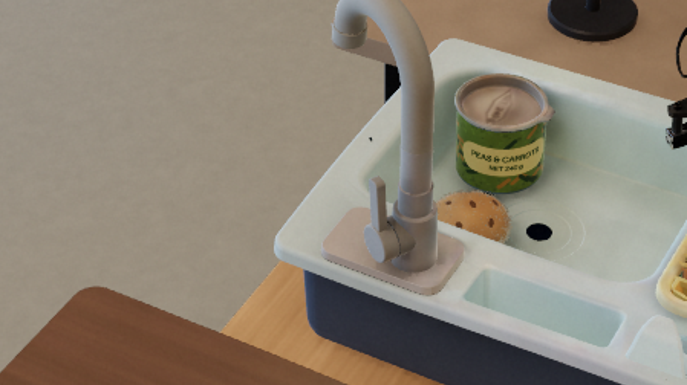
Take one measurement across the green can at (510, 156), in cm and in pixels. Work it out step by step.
Actual span ≈ 6.2 cm
Edge pixels: (456, 150), (543, 161)
Span in the image = sqrt((543 - 456)^2 + (161 - 150)^2) = 88 px
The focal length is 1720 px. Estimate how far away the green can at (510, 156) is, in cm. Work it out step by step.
Distance = focal length * actual span / span in the image = 1720 * 6.2 / 88 = 121.2 cm
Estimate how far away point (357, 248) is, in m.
1.08
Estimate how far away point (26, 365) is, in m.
1.00
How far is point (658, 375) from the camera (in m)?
1.00
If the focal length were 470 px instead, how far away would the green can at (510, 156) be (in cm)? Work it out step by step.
Distance = focal length * actual span / span in the image = 470 * 6.2 / 88 = 33.1 cm
